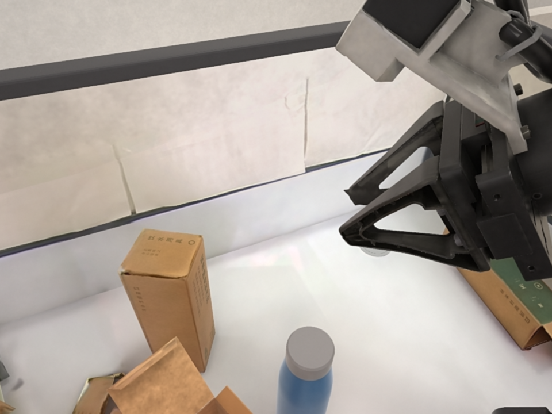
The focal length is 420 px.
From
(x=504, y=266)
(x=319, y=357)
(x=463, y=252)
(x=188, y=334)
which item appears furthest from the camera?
(x=504, y=266)

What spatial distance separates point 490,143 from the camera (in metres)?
0.19

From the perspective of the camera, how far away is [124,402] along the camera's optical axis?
30.0 centimetres

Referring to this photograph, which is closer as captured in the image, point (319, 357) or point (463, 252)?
point (463, 252)

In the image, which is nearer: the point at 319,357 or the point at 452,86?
the point at 452,86

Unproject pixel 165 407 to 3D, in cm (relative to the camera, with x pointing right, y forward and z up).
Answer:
(-8.2, 31.4, -14.9)

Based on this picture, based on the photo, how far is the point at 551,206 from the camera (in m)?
0.19

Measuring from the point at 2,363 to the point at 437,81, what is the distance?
61.4 centimetres

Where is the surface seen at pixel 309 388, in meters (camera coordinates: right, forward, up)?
(0.031, 0.386, -0.167)

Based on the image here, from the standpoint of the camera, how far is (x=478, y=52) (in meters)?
0.18

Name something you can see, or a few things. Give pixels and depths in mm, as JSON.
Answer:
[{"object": "water bottle", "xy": [315, 374], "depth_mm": 369}, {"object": "standing brown box", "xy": [171, 285], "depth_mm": 432}]

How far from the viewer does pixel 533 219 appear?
17.2 centimetres

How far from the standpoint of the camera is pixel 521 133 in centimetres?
17.3

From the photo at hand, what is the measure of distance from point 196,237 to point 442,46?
13.55 inches

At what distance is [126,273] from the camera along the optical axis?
0.43m

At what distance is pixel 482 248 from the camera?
0.21 metres

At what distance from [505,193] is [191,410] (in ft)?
0.90

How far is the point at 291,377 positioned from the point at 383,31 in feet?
1.04
